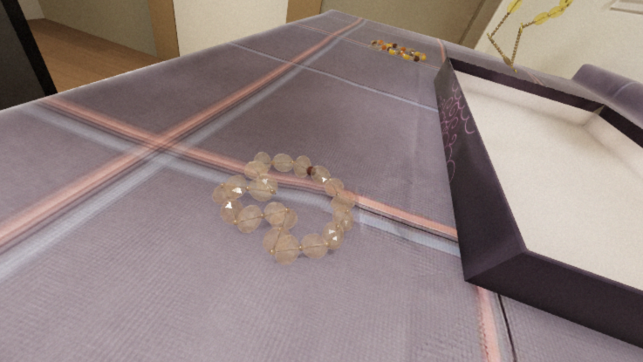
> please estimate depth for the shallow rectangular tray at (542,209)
roughly 17.0 cm
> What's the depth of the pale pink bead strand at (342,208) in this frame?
roughly 11.8 cm
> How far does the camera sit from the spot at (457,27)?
roughly 139.7 cm
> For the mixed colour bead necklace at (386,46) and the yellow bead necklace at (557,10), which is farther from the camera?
the mixed colour bead necklace
